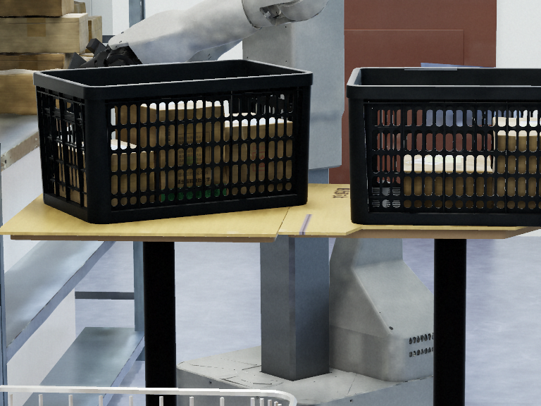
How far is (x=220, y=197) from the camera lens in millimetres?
3881

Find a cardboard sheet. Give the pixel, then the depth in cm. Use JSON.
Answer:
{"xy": [330, 208], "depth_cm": 391.6}

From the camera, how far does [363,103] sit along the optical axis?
3687mm

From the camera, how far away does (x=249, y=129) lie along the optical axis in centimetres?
387.8

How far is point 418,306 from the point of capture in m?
4.66

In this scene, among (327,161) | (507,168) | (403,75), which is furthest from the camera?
(327,161)

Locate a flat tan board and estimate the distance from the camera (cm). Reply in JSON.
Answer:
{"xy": [231, 224], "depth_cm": 376.0}

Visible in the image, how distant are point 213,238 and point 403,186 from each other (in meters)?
0.37

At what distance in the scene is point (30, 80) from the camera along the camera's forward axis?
4451 mm

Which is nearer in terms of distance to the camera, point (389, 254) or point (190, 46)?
point (190, 46)

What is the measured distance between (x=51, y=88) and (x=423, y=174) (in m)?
0.75

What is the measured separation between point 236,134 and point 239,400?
845 millimetres

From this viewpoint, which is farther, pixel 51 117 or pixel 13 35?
pixel 13 35

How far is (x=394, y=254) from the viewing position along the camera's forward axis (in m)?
4.76

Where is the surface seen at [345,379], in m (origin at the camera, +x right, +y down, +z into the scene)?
(0.172, 0.404, 4.583)

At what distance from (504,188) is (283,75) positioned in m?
0.49

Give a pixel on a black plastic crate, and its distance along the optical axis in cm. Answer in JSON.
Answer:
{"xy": [208, 82], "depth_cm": 380.4}

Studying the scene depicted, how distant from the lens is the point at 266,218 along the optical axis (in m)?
3.82

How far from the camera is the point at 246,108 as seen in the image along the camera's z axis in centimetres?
417.6

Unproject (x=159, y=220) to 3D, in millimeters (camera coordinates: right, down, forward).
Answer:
(-211, 33, 3812)
